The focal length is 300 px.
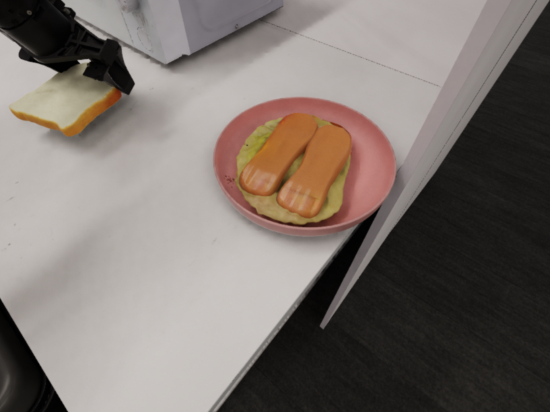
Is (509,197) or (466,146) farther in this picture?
(466,146)

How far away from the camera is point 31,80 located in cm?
48.4

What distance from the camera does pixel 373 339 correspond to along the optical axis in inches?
37.99

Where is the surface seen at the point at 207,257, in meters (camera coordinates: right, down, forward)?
(-0.070, 0.052, 0.306)

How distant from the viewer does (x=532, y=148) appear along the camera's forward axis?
4.728 feet

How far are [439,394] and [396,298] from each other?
0.894 feet

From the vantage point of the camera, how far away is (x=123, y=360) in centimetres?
25.4

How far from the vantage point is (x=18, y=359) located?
688mm

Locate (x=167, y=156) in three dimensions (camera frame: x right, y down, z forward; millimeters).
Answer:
(-142, -65, 386)

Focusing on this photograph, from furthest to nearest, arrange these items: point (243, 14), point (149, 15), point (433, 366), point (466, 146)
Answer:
point (466, 146)
point (433, 366)
point (243, 14)
point (149, 15)

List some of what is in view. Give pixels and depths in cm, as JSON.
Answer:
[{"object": "lettuce", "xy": [334, 193], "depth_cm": 31.7}, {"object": "bread slice", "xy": [69, 109], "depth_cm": 35.9}, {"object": "orange-brown meat", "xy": [312, 197], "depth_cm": 30.8}]

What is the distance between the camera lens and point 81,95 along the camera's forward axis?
1.221 ft

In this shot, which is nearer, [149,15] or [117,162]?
[117,162]

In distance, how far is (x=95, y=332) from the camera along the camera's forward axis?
0.871 ft

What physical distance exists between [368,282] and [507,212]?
676mm

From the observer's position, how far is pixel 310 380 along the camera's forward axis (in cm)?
90.1

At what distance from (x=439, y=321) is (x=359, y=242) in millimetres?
349

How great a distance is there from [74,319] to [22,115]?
10.90 inches
